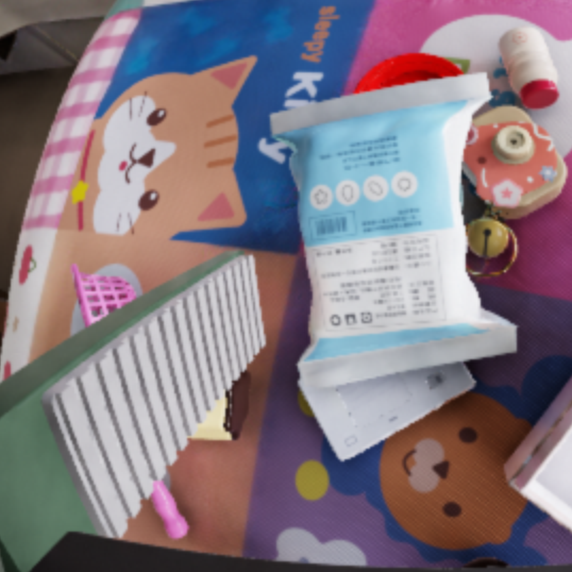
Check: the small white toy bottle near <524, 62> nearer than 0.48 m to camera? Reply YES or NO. YES
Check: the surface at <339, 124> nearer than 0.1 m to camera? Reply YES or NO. NO
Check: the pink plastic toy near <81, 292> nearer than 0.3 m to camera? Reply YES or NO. YES
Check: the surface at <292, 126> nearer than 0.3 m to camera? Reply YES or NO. YES
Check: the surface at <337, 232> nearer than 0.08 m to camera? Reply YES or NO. NO
